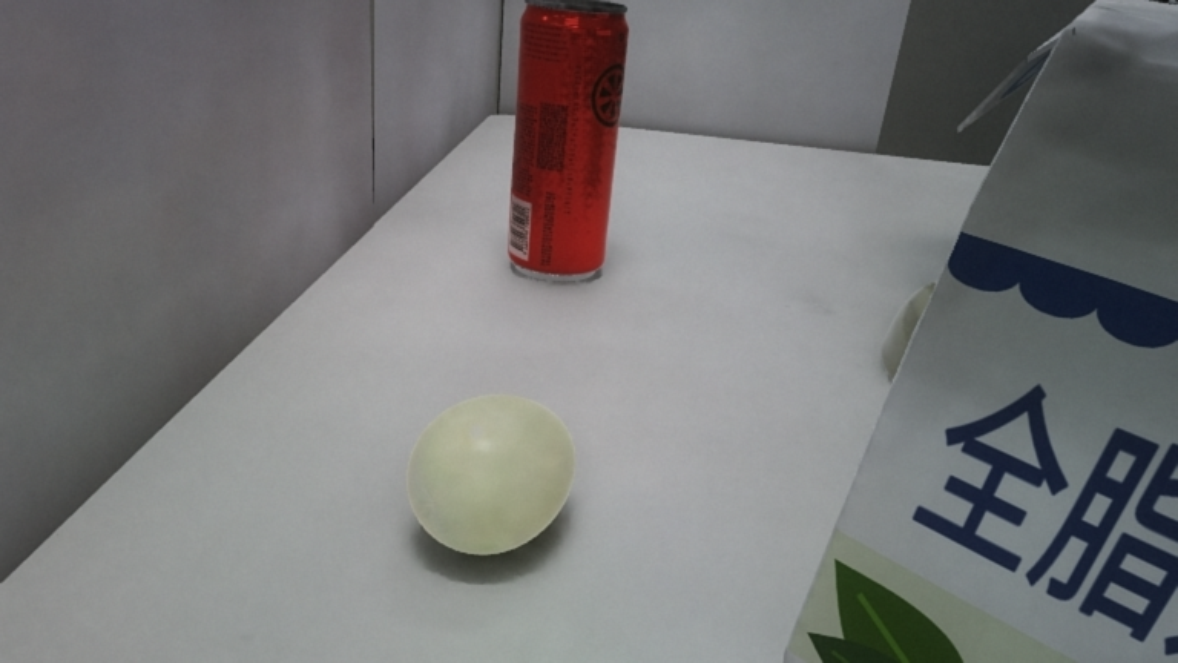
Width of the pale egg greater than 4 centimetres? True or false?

true

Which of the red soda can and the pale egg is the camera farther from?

the red soda can

